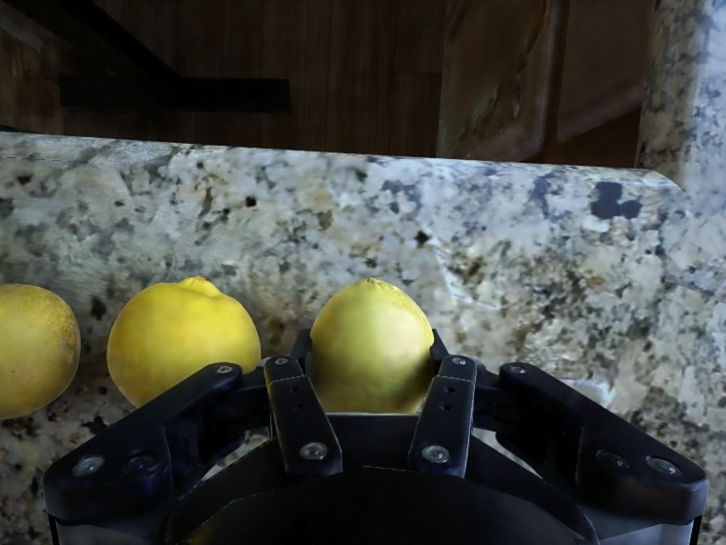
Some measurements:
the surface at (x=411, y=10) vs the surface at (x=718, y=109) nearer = The surface at (x=718, y=109)
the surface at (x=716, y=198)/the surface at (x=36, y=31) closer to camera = The surface at (x=716, y=198)
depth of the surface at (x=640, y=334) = 0.204m
